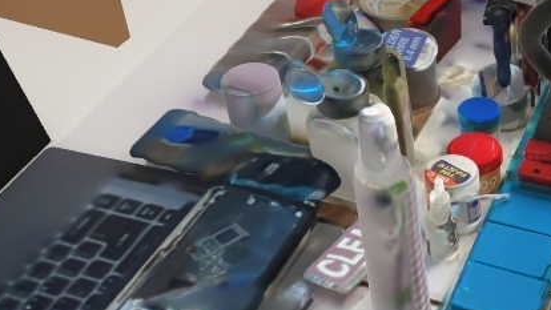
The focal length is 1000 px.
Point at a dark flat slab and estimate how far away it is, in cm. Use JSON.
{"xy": [234, 145], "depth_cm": 75.3}
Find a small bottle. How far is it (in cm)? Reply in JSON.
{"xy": [441, 221], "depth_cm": 64.5}
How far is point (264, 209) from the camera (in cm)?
69.5
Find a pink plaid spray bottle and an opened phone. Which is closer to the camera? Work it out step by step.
Pink plaid spray bottle: pixel (391, 225), depth ≈ 55.3 cm
Opened phone: pixel (173, 292), depth ≈ 64.0 cm
Depths: 55.3 < 64.0
Closer to the camera: pink plaid spray bottle
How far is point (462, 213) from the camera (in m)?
0.668
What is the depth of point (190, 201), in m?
0.740
